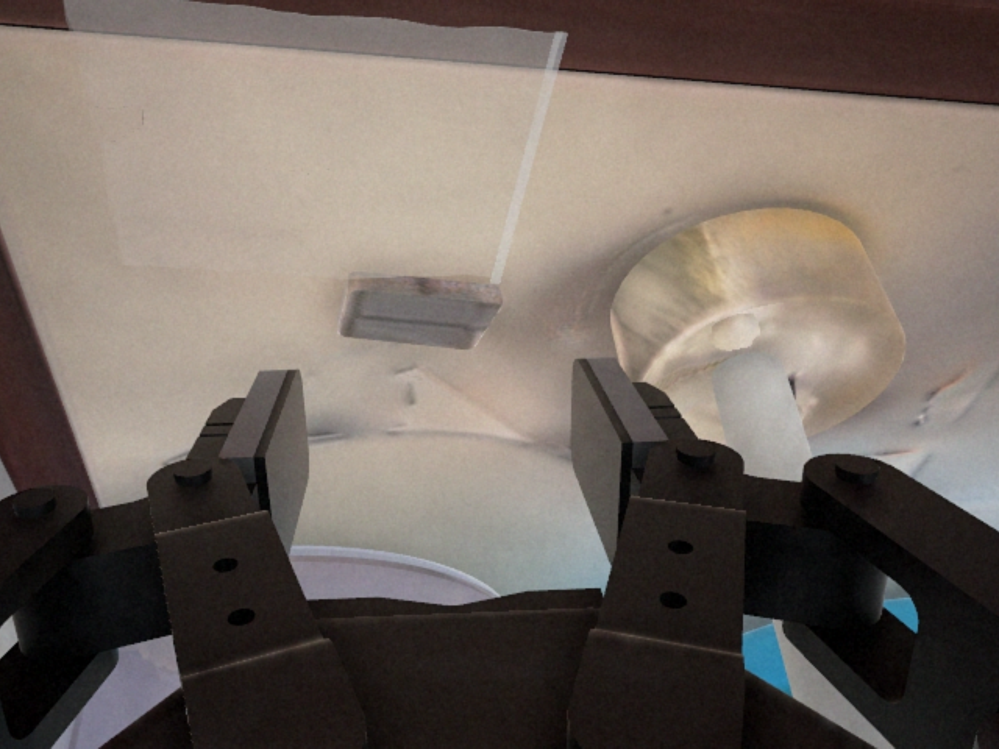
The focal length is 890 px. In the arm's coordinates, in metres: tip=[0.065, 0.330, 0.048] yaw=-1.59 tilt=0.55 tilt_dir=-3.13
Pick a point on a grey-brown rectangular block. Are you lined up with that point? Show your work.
Grey-brown rectangular block: at (362, 303)
Going straight down, the gripper lands at: (427, 262)
Gap right in the image: about -0.014 m
Gap up in the image: about -0.008 m
Image right, in the arm's axes = (cos(yaw), sin(yaw)) = (cos(-1.59), sin(-1.59)) = (-0.019, -1.000)
Image up, in the arm's axes = (-sin(yaw), cos(yaw)) = (1.000, -0.019)
Move = gap right * image right + gap up * image up = -0.014 * (-0.019, -1.000) + (-0.008) * (1.000, -0.019) = (-0.008, 0.014) m
New position = tip + move = (0.065, 0.330) + (-0.008, 0.014) = (0.057, 0.344) m
Distance to move = sqrt((-0.008)^2 + 0.014^2) = 0.016 m
Lined up (within 0.02 m)? 0.016 < 0.02, so yes
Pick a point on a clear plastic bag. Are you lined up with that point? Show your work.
Clear plastic bag: at (186, 81)
Going straight down, the gripper lands at: (427, 262)
Gap right in the image: about -0.037 m
Gap up in the image: about 0.046 m
Image right, in the arm's axes = (cos(yaw), sin(yaw)) = (cos(-1.59), sin(-1.59)) = (-0.019, -1.000)
Image up, in the arm's axes = (-sin(yaw), cos(yaw)) = (1.000, -0.019)
Move = gap right * image right + gap up * image up = -0.037 * (-0.019, -1.000) + 0.046 * (1.000, -0.019) = (0.047, 0.036) m
New position = tip + move = (0.065, 0.330) + (0.047, 0.036) = (0.112, 0.366) m
Distance to move = sqrt(0.047^2 + 0.036^2) = 0.059 m
Lined up (within 0.02 m)? 0.059 >= 0.02, so no
